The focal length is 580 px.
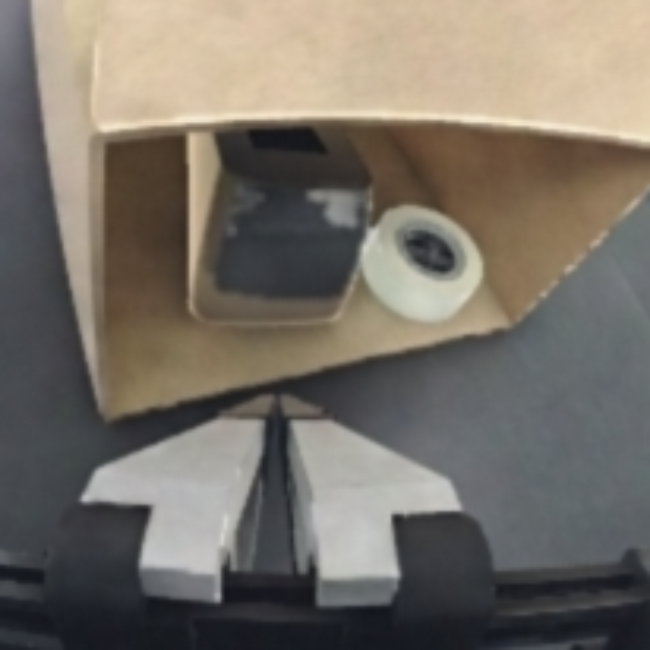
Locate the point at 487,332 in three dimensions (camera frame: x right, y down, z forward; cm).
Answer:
(7.4, 0.3, 25.7)

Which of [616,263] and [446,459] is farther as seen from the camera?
[616,263]

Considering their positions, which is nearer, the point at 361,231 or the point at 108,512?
the point at 108,512

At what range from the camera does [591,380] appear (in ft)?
0.872

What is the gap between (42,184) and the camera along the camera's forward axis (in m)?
0.230

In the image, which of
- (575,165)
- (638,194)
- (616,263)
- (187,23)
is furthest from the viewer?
(616,263)

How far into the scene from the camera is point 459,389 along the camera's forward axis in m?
0.236

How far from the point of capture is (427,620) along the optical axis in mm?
73

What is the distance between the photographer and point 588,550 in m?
0.214

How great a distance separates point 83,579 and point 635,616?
92mm

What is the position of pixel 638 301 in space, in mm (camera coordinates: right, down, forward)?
(190, -18, 316)

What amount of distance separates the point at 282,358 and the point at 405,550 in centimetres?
14.0

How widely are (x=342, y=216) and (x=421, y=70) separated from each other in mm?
94

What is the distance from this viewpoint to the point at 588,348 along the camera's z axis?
0.909 ft

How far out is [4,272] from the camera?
0.661 feet

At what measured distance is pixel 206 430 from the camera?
0.121m

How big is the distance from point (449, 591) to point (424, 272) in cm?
17.3
